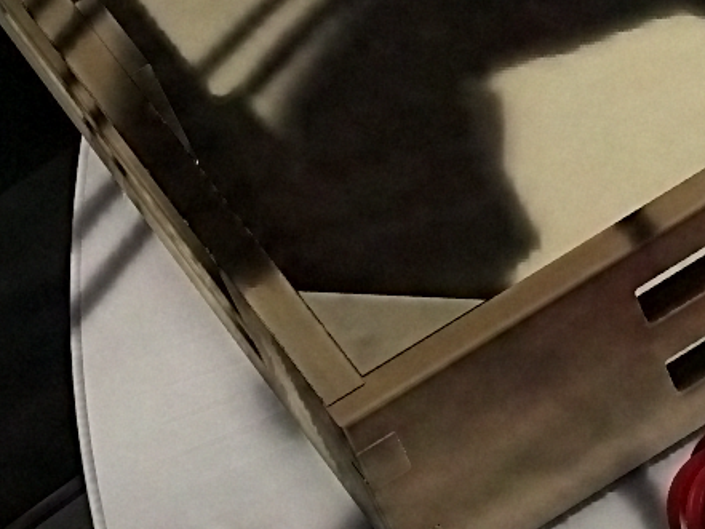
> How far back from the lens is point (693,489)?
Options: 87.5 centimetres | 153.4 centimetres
87.5 centimetres
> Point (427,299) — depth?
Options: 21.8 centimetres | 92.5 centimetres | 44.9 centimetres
92.5 centimetres
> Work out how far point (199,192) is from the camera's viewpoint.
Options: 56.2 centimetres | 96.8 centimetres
96.8 centimetres
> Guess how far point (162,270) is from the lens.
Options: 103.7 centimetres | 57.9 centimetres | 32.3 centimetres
103.7 centimetres
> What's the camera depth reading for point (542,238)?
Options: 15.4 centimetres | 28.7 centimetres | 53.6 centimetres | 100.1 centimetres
100.1 centimetres
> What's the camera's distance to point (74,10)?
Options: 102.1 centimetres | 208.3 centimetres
102.1 centimetres
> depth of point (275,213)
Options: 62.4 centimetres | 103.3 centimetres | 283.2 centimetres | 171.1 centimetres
103.3 centimetres
